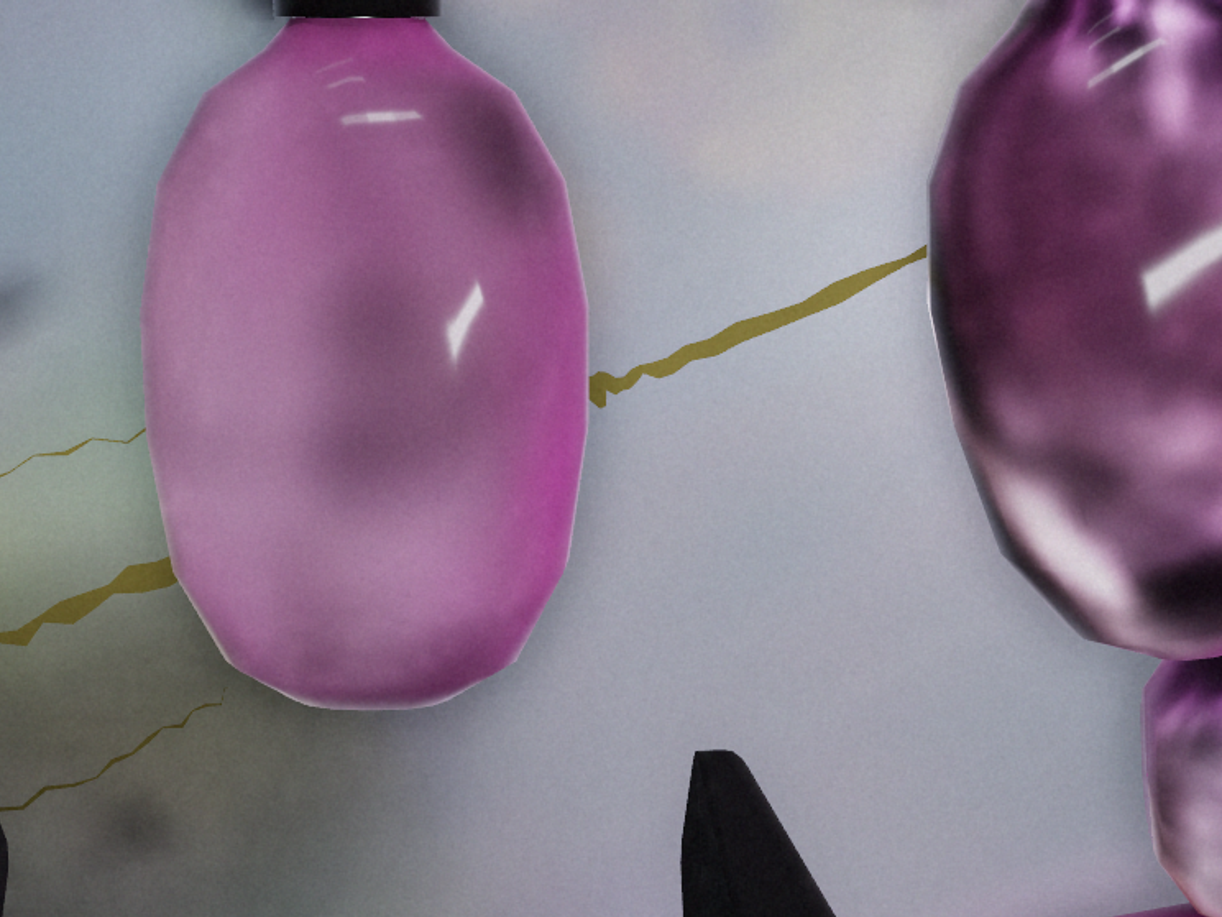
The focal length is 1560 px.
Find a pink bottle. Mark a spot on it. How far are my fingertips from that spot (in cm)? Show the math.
Where the fingertips would meet: at (339, 794), depth ≈ 12.0 cm
Pink bottle: at (399, 252), depth ≈ 12.9 cm
Forward = object depth − fingertip depth = 12.9 − 12.0 = 0.9 cm
Right of the fingertips ≈ 0.4 cm
Down from the fingertips ≈ -4.3 cm
Total distance = √(forward² + right² + down²) = √(0.9² + 0.4² + (-4.3)²) = 4.4 cm
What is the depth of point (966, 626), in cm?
16.1
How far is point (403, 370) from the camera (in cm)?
13.2
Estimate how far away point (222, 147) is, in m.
0.129
